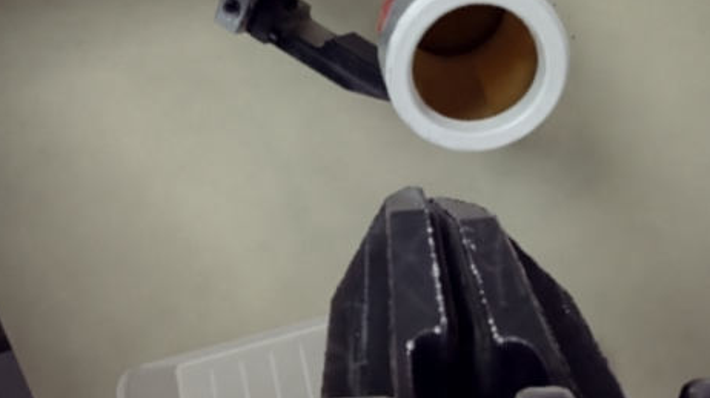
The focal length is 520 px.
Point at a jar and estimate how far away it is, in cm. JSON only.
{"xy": [492, 54], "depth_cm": 20.6}
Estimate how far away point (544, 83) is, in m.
0.128
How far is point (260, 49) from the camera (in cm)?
26.6
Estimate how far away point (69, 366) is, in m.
0.231
